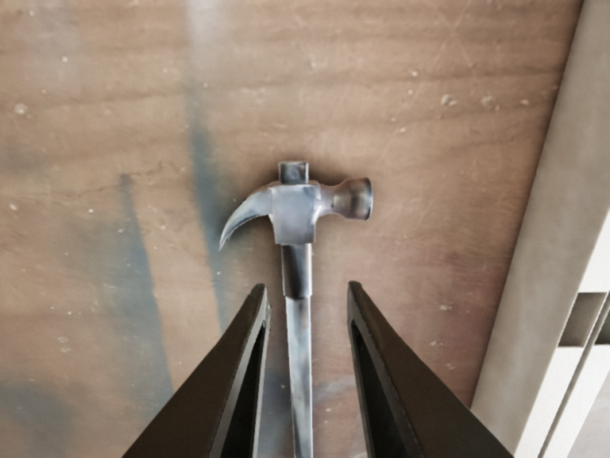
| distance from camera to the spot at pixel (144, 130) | 0.14 meters |
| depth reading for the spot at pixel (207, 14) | 0.12 meters |
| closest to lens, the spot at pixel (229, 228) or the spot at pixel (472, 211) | the spot at pixel (229, 228) |
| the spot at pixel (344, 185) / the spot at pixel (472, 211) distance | 0.09 meters |
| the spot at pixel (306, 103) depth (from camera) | 0.14 meters |
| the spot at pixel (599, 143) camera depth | 0.12 meters |
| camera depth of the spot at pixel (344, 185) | 0.13 meters |
